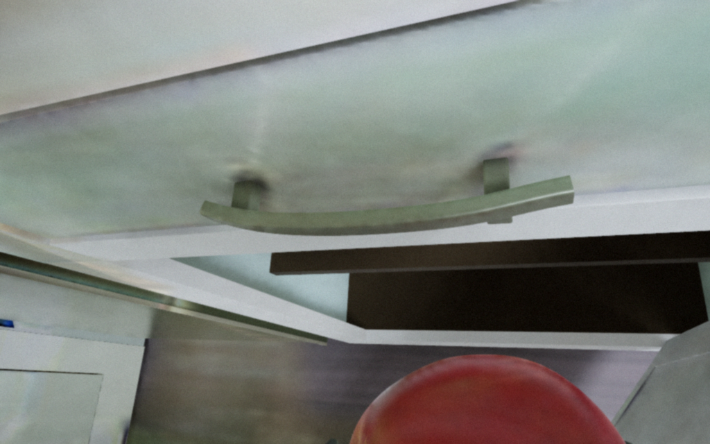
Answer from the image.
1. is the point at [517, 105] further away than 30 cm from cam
no
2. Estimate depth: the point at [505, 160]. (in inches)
~6.6 in
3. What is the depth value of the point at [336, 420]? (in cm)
~93.8 cm
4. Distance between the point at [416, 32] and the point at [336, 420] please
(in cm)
~93.6 cm
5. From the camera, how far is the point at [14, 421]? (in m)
~0.827 m
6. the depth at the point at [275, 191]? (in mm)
~210 mm
